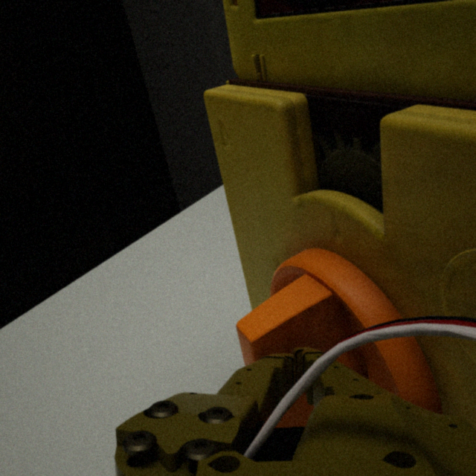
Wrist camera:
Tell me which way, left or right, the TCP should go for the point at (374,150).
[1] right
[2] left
[1]
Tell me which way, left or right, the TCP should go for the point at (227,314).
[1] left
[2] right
[1]
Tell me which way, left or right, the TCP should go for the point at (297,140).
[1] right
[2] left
[1]
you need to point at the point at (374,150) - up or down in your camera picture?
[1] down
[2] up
[2]
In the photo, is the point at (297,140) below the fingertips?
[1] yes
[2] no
[2]
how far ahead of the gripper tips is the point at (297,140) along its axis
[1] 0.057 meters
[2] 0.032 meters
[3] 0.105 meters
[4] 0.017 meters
[2]
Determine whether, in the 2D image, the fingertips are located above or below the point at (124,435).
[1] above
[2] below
[1]
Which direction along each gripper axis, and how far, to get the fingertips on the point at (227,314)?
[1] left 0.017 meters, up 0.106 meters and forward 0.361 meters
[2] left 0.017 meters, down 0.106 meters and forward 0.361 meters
[2]
